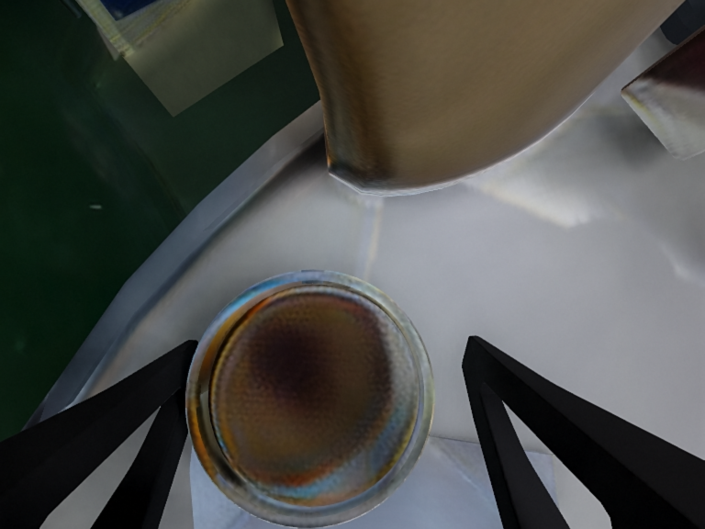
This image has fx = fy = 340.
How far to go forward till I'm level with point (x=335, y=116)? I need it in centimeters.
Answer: 1.2 centimeters
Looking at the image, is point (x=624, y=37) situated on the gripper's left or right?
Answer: right
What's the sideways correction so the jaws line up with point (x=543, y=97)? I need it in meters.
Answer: right: 0.060 meters
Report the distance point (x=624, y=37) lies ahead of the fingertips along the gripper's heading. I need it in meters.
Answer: 0.024 meters
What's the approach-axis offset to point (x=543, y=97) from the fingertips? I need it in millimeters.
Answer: 20 millimeters
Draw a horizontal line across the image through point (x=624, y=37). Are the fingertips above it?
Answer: no
